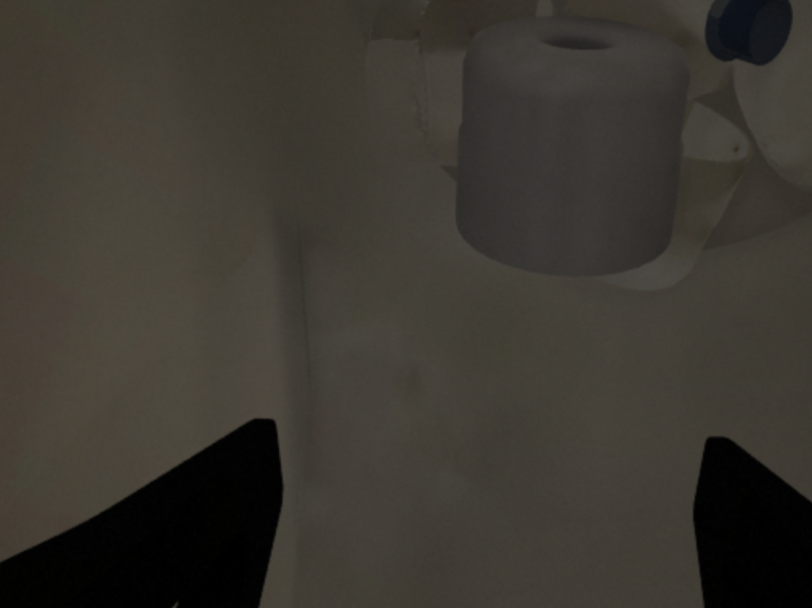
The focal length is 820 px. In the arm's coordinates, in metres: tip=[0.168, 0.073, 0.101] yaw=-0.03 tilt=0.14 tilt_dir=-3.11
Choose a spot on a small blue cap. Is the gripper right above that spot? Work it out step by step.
Small blue cap: at (764, 31)
Where the gripper would land: (559, 197)
Gap right in the picture ≈ 0.051 m
Gap up in the picture ≈ 0.030 m
Picture right, in the arm's axes = (cos(yaw), sin(yaw)) = (cos(-0.03), sin(-0.03)) = (1.000, -0.030)
Picture up, in the arm's axes = (-sin(yaw), cos(yaw)) = (0.030, 1.000)
Move = gap right * picture right + gap up * picture up = 0.051 * (1.000, -0.030) + 0.030 * (0.030, 1.000) = (0.052, 0.028) m
Goal = tip + move = (0.168, 0.073) + (0.052, 0.028) = (0.220, 0.101) m
Distance to move = sqrt(0.052^2 + 0.028^2) = 0.059 m
Lined up (within 0.02 m)? 0.059 >= 0.02, so no
